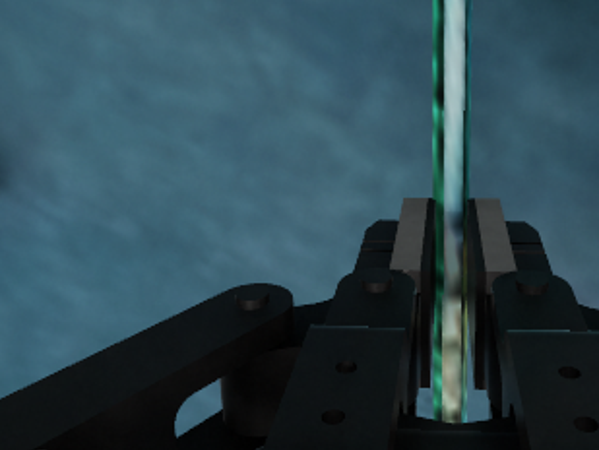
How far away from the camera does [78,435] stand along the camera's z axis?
0.302ft

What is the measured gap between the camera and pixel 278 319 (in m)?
0.111

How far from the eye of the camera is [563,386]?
8.1 centimetres

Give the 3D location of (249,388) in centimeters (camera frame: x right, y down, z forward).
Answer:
(-0.7, 2.3, 11.4)

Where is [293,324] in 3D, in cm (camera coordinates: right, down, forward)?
(0.0, 1.4, 11.5)

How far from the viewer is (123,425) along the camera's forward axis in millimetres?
96

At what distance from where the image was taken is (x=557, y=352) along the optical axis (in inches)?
3.44

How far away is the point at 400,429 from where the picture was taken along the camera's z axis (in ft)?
0.287

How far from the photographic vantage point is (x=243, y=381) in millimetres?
114

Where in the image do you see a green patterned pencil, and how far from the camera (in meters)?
(452, 353), 0.163 meters

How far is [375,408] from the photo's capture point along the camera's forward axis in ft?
0.266
